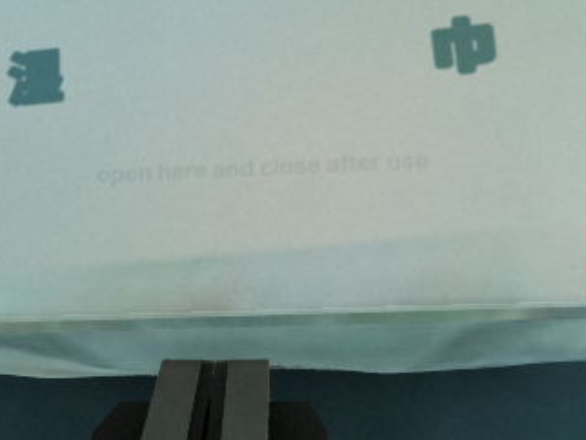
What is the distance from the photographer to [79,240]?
3.85 inches

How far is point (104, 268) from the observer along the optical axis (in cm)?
9.7

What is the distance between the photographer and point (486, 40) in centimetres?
9.6

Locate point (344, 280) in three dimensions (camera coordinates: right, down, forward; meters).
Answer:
(0.006, 0.007, 0.094)

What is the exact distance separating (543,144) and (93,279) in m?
0.058

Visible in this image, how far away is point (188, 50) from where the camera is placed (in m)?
0.100

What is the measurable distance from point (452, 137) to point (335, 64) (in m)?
0.017

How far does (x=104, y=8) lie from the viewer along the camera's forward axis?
102mm

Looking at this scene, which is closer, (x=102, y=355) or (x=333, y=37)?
(x=333, y=37)

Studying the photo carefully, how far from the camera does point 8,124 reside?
101mm

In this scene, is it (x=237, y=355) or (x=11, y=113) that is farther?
(x=237, y=355)

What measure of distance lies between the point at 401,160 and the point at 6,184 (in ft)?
0.167

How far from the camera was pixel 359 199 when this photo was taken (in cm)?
9.5

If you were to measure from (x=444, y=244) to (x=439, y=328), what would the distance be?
0.101ft

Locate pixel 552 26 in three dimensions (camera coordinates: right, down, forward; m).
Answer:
(0.033, -0.024, 0.096)

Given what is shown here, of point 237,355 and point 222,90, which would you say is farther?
point 237,355

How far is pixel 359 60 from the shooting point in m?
0.098
